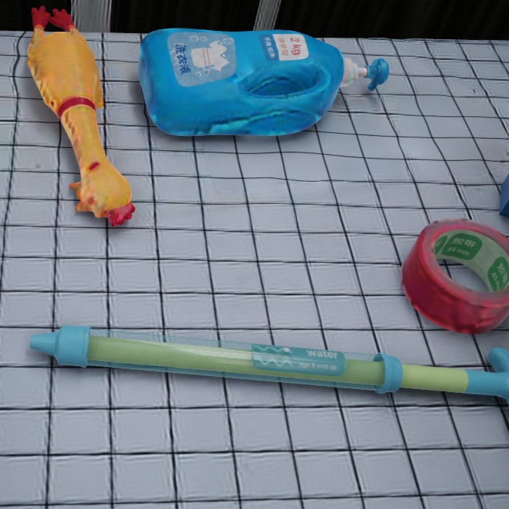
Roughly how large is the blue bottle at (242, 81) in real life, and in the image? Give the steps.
True size ≈ 22.4 cm
Edge pixels: (139, 81), (341, 81)
Size in the image = 341 − 139 = 202 px
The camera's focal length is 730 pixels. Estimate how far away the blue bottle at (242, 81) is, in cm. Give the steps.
Depth = focal length × true size ÷ size in the image = 730 × 22.4 ÷ 202 = 81.0 cm
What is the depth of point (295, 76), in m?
0.82
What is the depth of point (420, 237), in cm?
69.3
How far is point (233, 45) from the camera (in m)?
0.81
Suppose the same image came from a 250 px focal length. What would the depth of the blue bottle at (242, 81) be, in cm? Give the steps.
Depth = focal length × true size ÷ size in the image = 250 × 22.4 ÷ 202 = 27.7 cm
